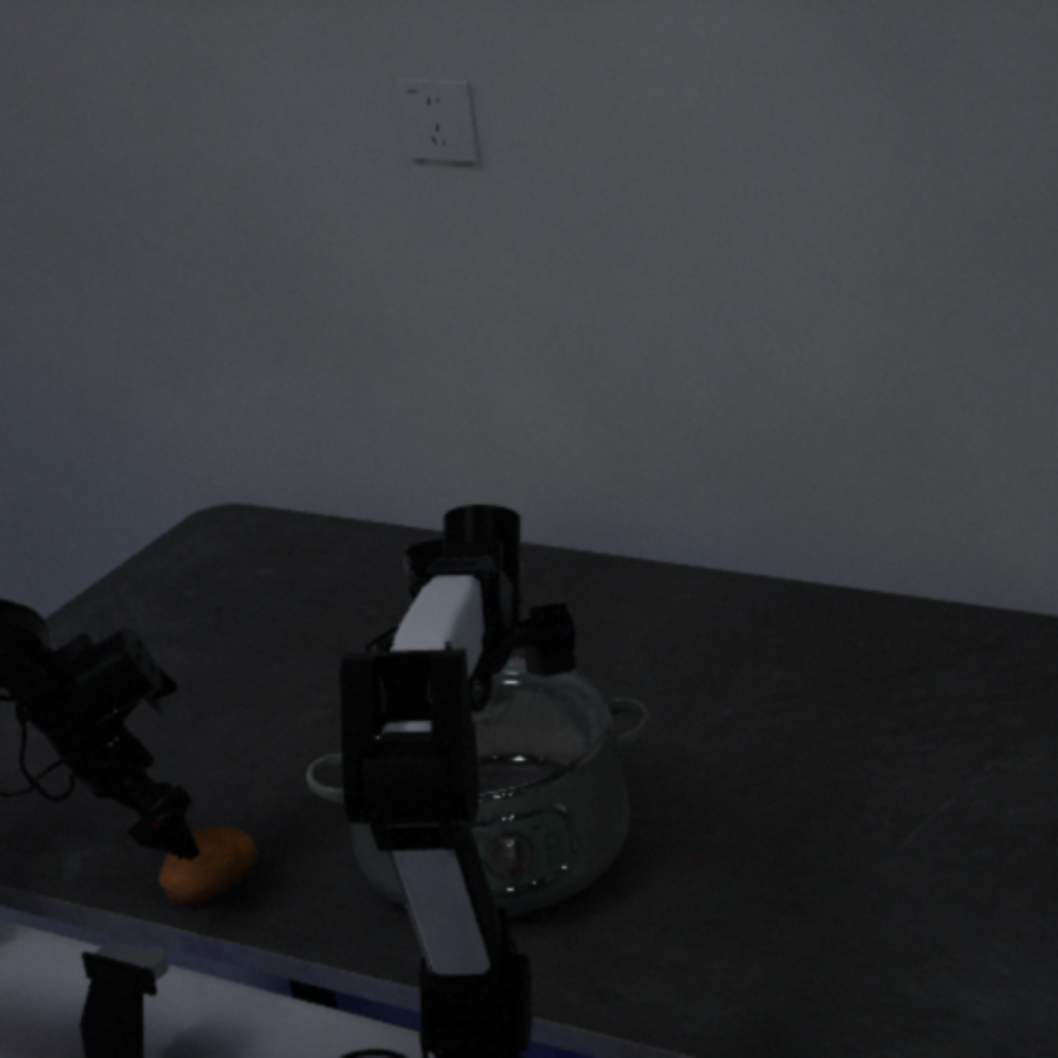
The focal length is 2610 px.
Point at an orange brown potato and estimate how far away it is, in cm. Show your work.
Pixel: (192, 882)
Edges: (168, 897), (244, 833)
Span in the image = sqrt((244 - 168)^2 + (897 - 833)^2) = 99 px
Real span ≈ 8.9 cm
Distance from the camera = focal length * real span / span in the image = 2610 * 8.9 / 99 = 234.6 cm
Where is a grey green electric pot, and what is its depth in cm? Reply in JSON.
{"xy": [569, 847], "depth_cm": 223.4}
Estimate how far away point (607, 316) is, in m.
2.760
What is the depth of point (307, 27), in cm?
279.9
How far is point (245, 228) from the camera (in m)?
2.969
